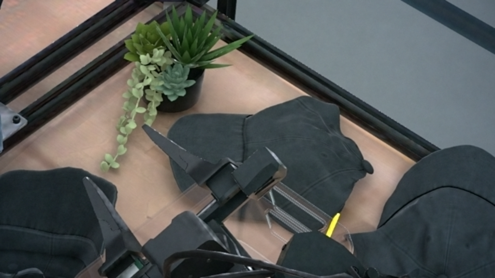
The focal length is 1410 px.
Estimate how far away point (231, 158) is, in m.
1.53
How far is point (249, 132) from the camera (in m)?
1.56
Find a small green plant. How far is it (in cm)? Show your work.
Position in the image: (172, 76)
Edges: (127, 52), (186, 109)
Apparent size = √((186 - 127)² + (109 - 52)²) = 82 px
Actual size ≈ 9.6 cm
Distance = focal length · actual size / apparent size = 1410 · 9.6 / 82 = 165.1 cm
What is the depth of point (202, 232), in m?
0.97
